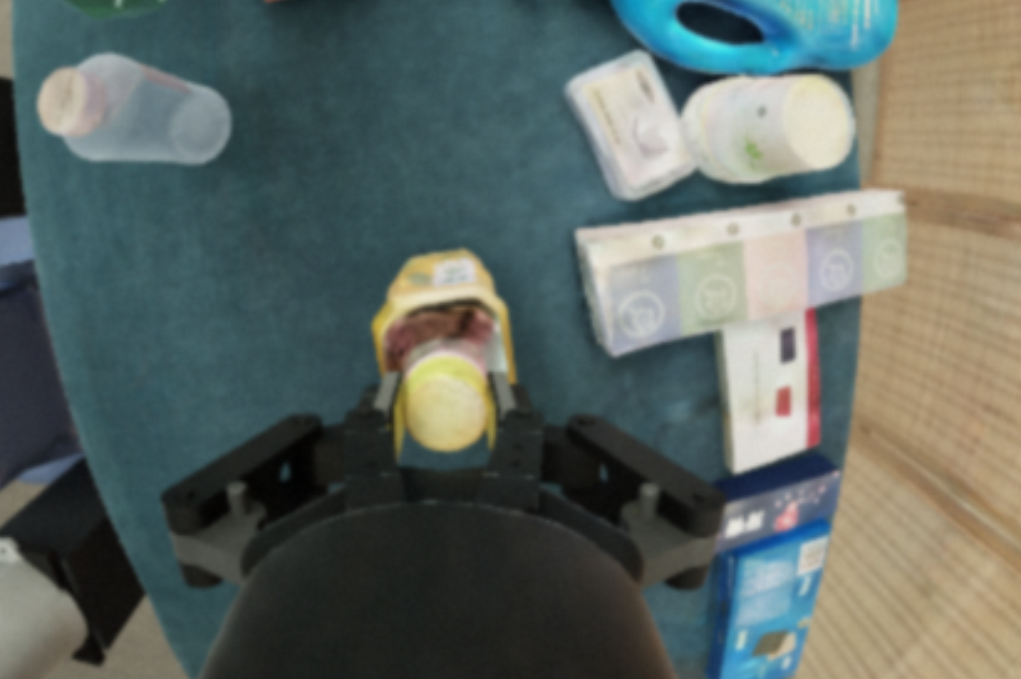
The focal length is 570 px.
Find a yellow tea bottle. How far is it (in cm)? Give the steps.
Location: (439, 320)
Opposite edges: (376, 317), (508, 317)
Apparent span = 508 - 376 = 132 px
Actual span ~ 5.8 cm
Distance from the camera = focal length * actual span / apparent span = 570 * 5.8 / 132 = 25.0 cm
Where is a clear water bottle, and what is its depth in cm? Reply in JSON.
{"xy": [194, 130], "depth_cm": 30.8}
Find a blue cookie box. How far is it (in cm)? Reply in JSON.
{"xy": [766, 576], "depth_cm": 40.2}
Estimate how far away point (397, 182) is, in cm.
38.1
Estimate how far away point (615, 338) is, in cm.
35.0
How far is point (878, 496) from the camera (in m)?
0.818
